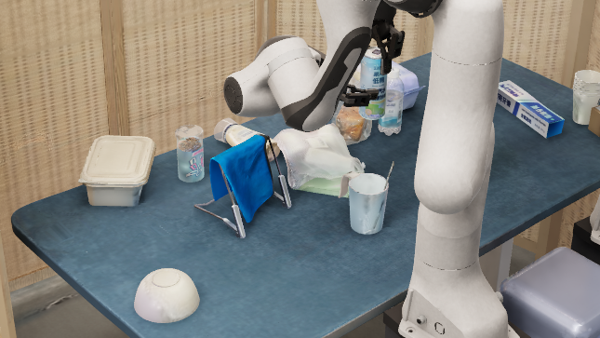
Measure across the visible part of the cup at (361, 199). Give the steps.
True size: about 12.1 cm
Endpoints: (357, 232), (366, 173)
Size in the image = sqrt((366 - 357)^2 + (232 - 173)^2) = 60 px
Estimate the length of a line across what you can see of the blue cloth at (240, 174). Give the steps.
True size: about 15.8 cm
Endpoints: (237, 145), (247, 222)
Size in the image = sqrt((247 - 237)^2 + (222 - 145)^2) = 78 px
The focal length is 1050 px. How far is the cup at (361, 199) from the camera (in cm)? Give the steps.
Depth = focal length * true size / size in the image = 1050 * 12.1 / 60 = 211.8 cm
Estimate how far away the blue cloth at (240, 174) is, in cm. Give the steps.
Depth = focal length * true size / size in the image = 1050 * 15.8 / 78 = 212.7 cm
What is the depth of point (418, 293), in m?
1.814
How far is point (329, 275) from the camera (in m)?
2.011
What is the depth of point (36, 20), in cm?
277.4
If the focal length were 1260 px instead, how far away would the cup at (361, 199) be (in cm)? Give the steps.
Depth = focal length * true size / size in the image = 1260 * 12.1 / 60 = 254.1 cm
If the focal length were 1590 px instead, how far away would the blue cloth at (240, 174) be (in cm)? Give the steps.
Depth = focal length * true size / size in the image = 1590 * 15.8 / 78 = 322.1 cm
